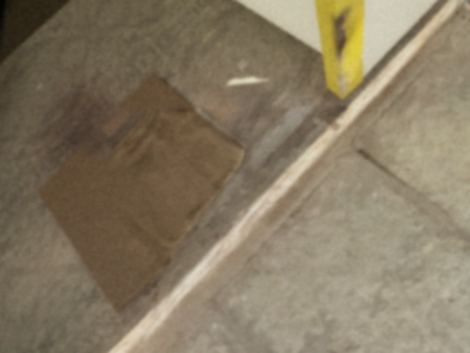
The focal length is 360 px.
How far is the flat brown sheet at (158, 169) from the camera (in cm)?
121.4
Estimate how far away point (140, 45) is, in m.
1.467
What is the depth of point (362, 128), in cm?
114.7
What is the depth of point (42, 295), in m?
1.240
